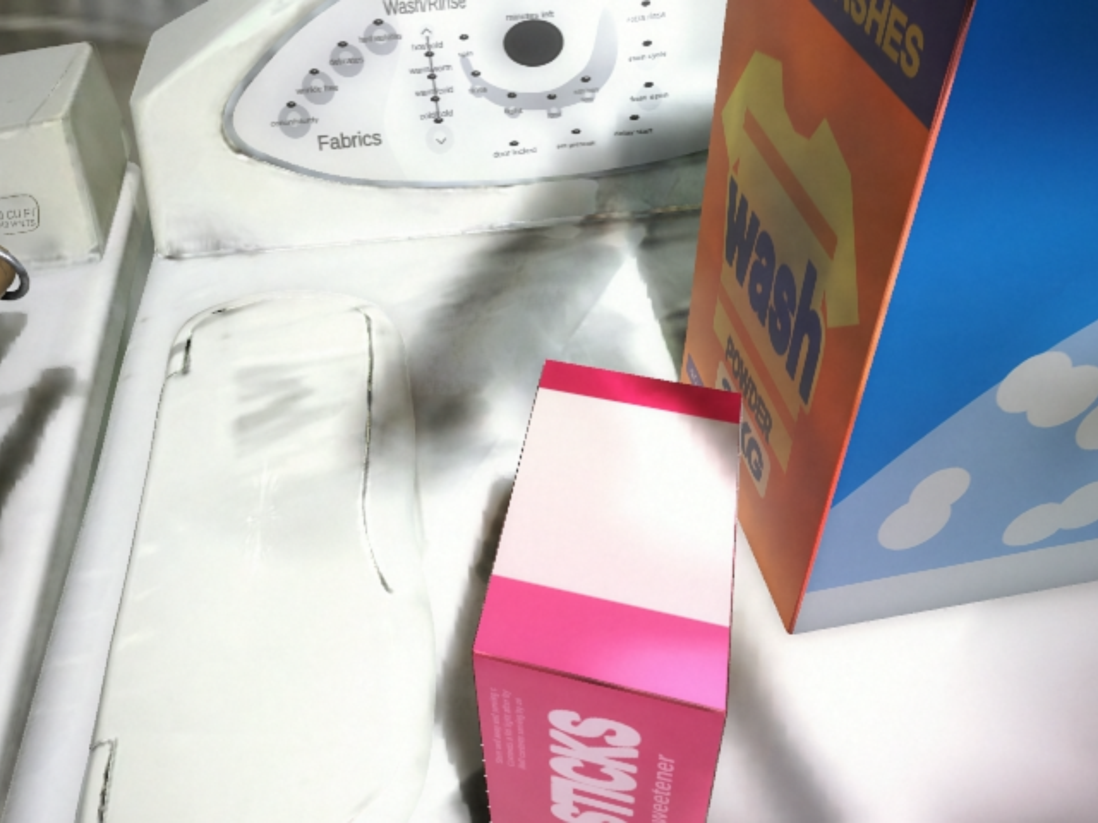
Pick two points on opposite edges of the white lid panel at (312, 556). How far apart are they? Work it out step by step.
Actual size ≈ 12.3 cm
Endpoints: (128, 556), (419, 556)
Size in pixels = 419 − 128 = 291 px
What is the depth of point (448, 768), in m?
0.38
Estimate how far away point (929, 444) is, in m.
0.34
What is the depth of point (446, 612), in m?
0.43
